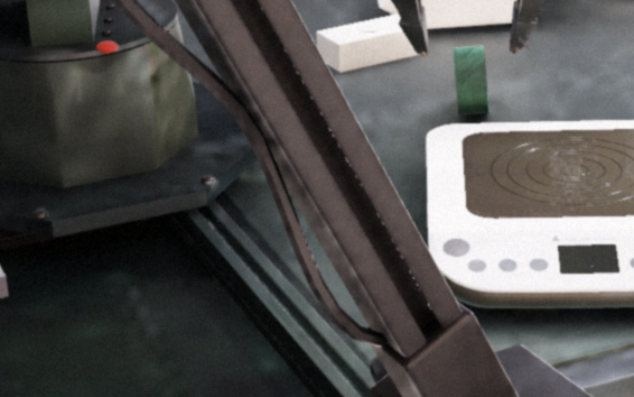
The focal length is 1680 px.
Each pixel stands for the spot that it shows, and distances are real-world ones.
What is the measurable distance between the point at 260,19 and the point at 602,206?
1.589 ft

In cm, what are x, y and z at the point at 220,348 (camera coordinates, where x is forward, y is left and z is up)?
(80.7, 4.6, -7.2)

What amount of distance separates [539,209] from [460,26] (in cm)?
37.2

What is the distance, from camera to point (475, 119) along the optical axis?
105.4cm

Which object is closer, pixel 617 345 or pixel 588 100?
pixel 617 345

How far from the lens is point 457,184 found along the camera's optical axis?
884 mm

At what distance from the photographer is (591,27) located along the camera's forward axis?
1203 millimetres

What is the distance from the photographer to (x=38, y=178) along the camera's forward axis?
916 mm

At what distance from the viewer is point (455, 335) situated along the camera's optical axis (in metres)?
0.447

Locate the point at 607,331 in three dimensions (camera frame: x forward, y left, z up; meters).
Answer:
(0.802, -0.138, -0.063)

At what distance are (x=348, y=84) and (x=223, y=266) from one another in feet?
0.968

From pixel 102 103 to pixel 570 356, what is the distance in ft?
0.949

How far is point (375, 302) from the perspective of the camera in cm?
43.3

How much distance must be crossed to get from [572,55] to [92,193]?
398 mm

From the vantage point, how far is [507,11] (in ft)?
3.926

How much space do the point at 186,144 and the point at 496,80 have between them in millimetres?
253

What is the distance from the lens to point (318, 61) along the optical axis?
15.73 inches

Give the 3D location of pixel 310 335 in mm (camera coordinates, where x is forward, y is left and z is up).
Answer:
(786, 3, -64)

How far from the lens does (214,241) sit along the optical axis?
868 millimetres
